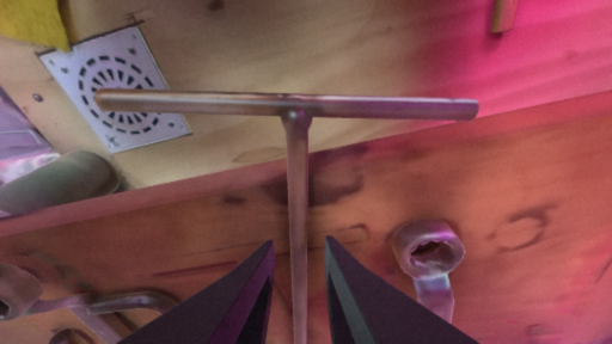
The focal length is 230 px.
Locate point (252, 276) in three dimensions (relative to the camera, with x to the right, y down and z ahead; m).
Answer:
(-0.015, 0.029, 0.064)

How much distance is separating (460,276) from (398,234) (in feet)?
0.181

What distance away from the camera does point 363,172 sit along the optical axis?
92mm

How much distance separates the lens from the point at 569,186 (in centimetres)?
9.6

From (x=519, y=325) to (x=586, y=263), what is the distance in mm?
64

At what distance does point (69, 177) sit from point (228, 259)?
387 mm

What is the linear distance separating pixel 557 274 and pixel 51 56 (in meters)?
0.571

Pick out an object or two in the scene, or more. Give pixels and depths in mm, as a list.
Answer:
- large ring spanner [17, 287]: 98 mm

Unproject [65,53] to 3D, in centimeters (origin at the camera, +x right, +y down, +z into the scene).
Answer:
(-32.8, -16.2, 31.1)

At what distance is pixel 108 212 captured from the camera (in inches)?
4.16

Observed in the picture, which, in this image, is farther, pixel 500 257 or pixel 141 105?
pixel 500 257

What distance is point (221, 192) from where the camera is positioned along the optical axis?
3.82 inches

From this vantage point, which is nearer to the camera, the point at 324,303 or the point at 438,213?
the point at 438,213

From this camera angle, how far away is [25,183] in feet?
1.002

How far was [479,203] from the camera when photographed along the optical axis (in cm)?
10.1

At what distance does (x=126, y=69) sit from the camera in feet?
1.075

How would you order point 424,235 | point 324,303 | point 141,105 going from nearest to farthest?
point 141,105
point 424,235
point 324,303

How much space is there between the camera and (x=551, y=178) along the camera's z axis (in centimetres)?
9.4
